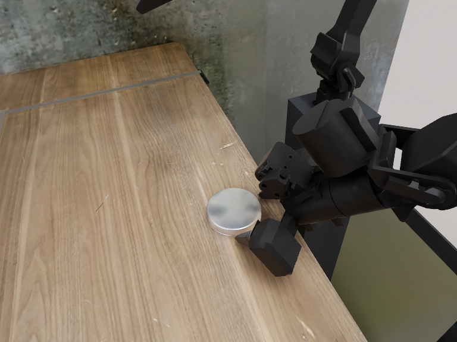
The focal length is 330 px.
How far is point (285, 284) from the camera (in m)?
0.426
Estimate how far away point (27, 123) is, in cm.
73.4
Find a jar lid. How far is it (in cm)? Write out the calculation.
Position in the image: (237, 211)
Edges: (206, 212), (261, 212)
Apparent size = 261 - 206 = 55 px
True size ≈ 8.1 cm
Depth = focal length · true size / apparent size = 330 · 8.1 / 55 = 48.6 cm
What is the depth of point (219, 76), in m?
1.151
